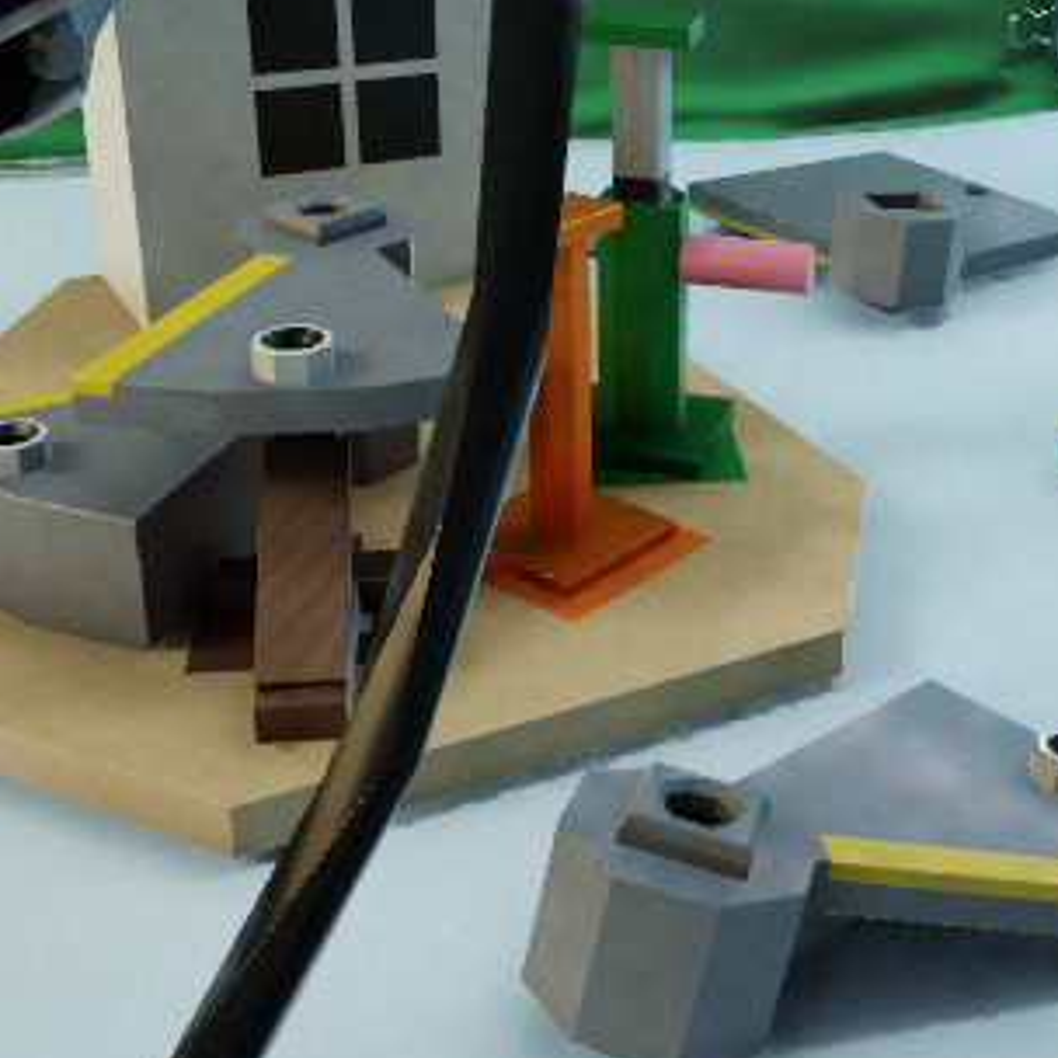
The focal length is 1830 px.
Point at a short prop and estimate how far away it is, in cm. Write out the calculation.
Position in the image: (314, 659)
Edge pixels: (254, 740), (342, 439)
Size in pixels = √((342 - 254)² + (740 - 439)²) = 314 px
Physical size ≈ 6.0 cm
Depth = focal length · physical size / size in pixels = 1830 · 6.0 / 314 = 35.0 cm
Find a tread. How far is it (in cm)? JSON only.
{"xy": [843, 830], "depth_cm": 28.7}
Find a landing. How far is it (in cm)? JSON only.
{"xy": [937, 217], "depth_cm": 54.7}
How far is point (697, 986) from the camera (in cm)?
25.9
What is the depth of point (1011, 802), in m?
0.31
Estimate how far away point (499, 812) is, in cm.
33.0
